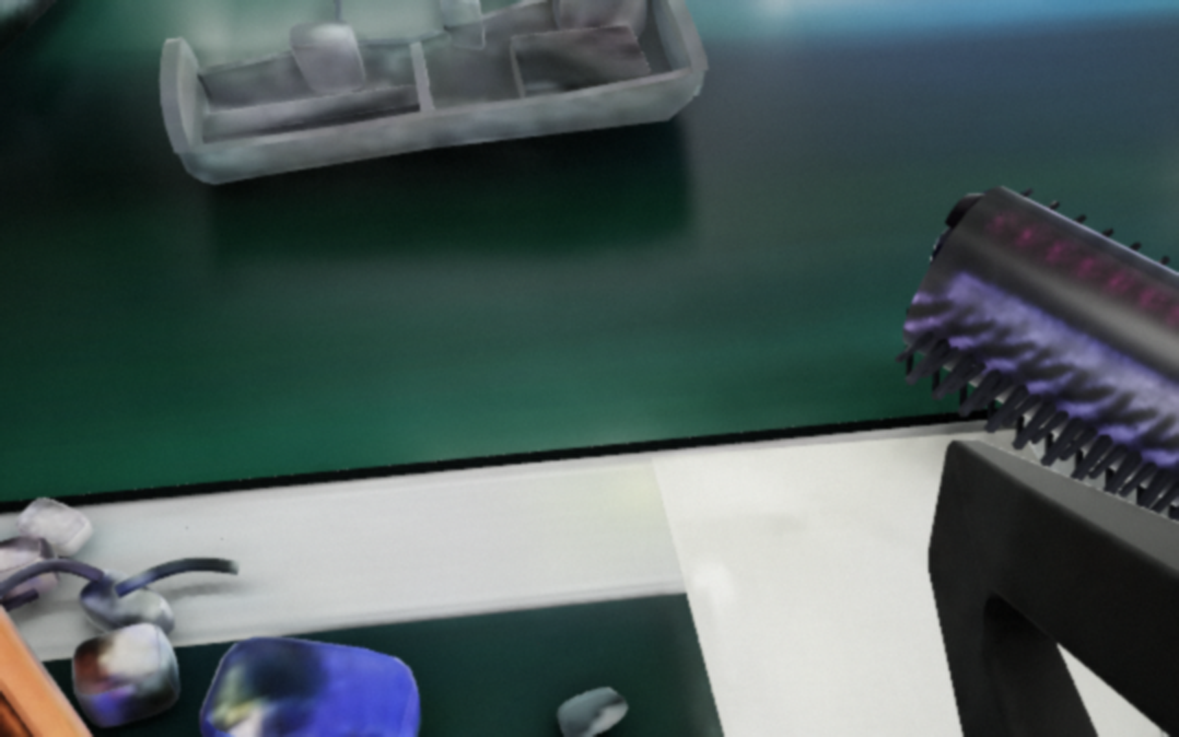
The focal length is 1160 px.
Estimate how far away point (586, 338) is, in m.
0.45
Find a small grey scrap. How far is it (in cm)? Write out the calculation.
Location: (581, 717)
Endpoints: (561, 727), (622, 697)
Apparent size = √((622 - 561)² + (727 - 697)²) = 68 px
Physical size ≈ 1.7 cm
Distance = focal length × physical size / apparent size = 1160 × 1.7 / 68 = 29.0 cm
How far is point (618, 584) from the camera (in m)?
0.33
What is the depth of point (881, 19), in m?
0.60
